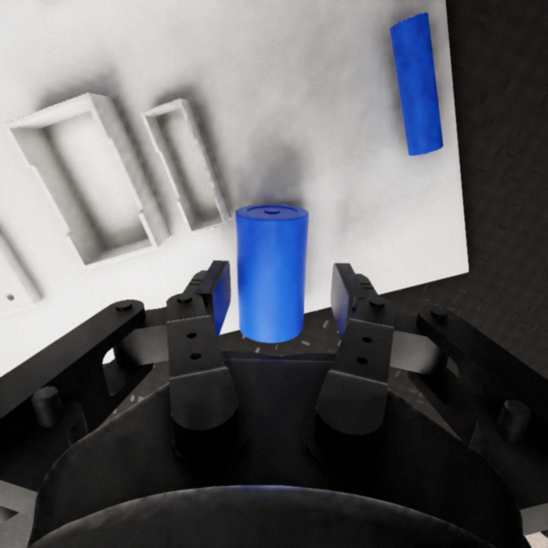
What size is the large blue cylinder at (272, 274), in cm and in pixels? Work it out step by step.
Physical size ≈ 6.5 cm
Opposite edges: (272, 204), (272, 343)
Size in the image = 343 - 204 = 139 px
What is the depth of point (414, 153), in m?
0.15
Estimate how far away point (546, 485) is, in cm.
6.4
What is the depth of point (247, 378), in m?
0.08
